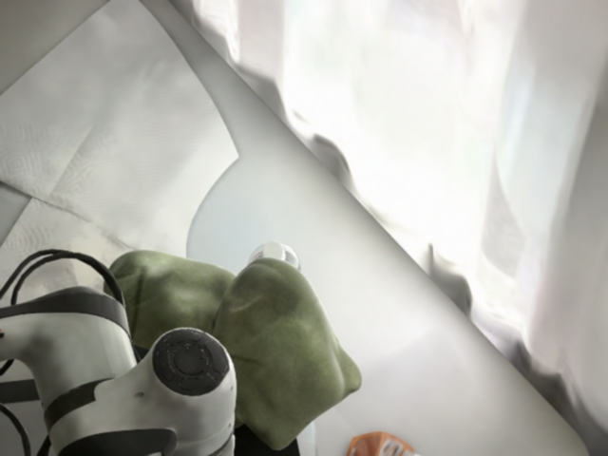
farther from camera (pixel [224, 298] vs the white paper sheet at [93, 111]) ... the white paper sheet at [93, 111]
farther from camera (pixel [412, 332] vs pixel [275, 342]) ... pixel [412, 332]
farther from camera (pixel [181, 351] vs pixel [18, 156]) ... pixel [18, 156]
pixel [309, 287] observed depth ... 2.26 m
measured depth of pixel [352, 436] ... 2.53 m
